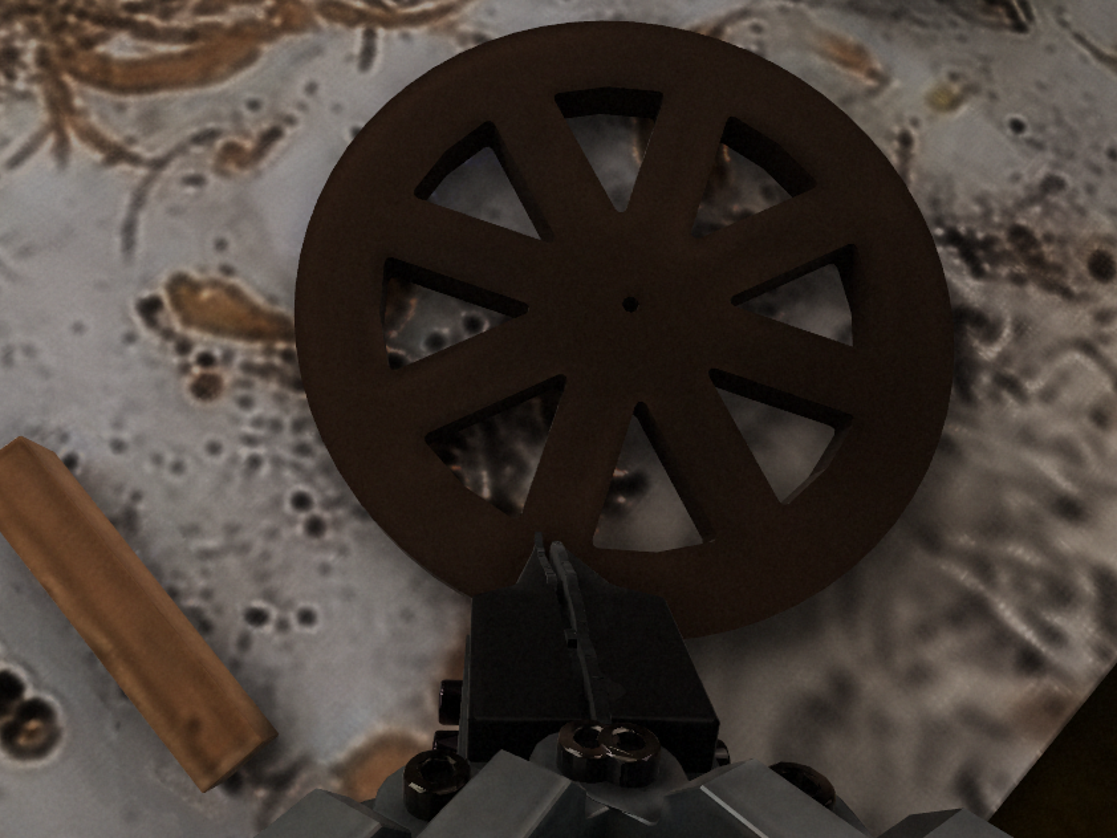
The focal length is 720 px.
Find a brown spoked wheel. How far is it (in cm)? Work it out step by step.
Position in the image: (637, 316)
Edges: (298, 262), (952, 383)
Size in the image = sqrt((952 - 298)^2 + (383 - 262)^2) = 665 px
Physical size ≈ 13.0 cm
Distance from the camera = focal length * physical size / size in the image = 720 * 13.0 / 665 = 14.1 cm
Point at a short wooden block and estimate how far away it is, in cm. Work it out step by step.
Position in the image: (100, 598)
Edges: (82, 637), (156, 580)
Size in the image = sqrt((156 - 82)^2 + (637 - 580)^2) = 93 px
Physical size ≈ 1.6 cm
Distance from the camera = focal length * physical size / size in the image = 720 * 1.6 / 93 = 12.4 cm
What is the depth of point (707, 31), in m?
0.165
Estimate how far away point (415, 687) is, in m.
0.134
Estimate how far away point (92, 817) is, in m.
0.128
